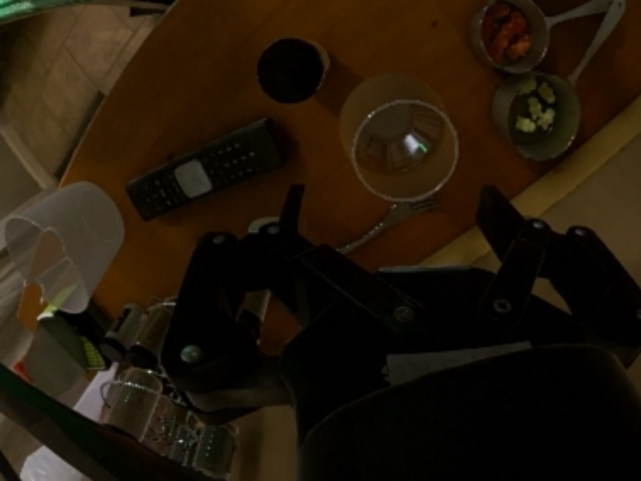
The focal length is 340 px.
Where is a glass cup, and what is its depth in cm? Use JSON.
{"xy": [399, 148], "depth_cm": 31.5}
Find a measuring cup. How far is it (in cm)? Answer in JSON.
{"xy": [570, 114], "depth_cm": 28.3}
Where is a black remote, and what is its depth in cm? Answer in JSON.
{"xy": [229, 168], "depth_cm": 30.6}
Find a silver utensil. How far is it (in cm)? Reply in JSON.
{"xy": [394, 210], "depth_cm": 35.6}
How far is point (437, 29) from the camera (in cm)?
27.9
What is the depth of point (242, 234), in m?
0.371
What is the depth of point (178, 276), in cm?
40.1
